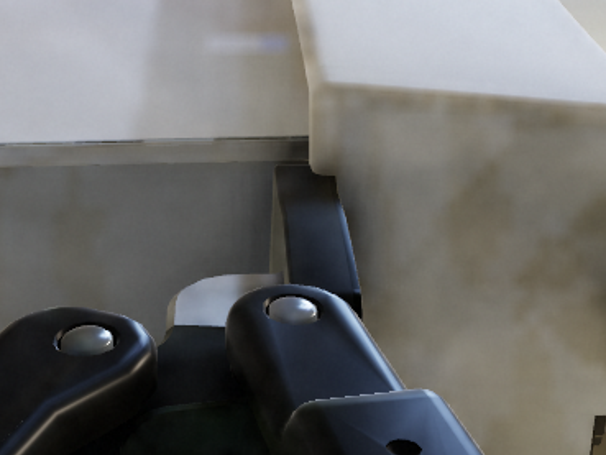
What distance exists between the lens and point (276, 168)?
0.544 ft

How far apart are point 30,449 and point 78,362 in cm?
1.2

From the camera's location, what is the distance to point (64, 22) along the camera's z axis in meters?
0.212

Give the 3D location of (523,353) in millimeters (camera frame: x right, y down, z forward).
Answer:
(27, 16, 174)

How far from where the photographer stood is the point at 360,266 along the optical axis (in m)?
0.168

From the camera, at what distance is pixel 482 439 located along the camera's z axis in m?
0.178

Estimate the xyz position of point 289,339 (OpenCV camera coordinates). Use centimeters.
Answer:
(-0.1, 1.0, 12.0)

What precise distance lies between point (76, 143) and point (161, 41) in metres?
0.039

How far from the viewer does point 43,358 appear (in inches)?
4.55

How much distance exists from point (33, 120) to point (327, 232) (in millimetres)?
49

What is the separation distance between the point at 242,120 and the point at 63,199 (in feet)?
0.081

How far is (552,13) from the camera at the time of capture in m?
0.203

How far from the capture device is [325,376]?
0.114 m

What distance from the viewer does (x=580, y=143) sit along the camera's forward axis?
6.43 inches

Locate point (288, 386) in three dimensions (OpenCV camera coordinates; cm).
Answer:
(-0.1, 1.3, 11.3)

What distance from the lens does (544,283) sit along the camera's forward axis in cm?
17.0
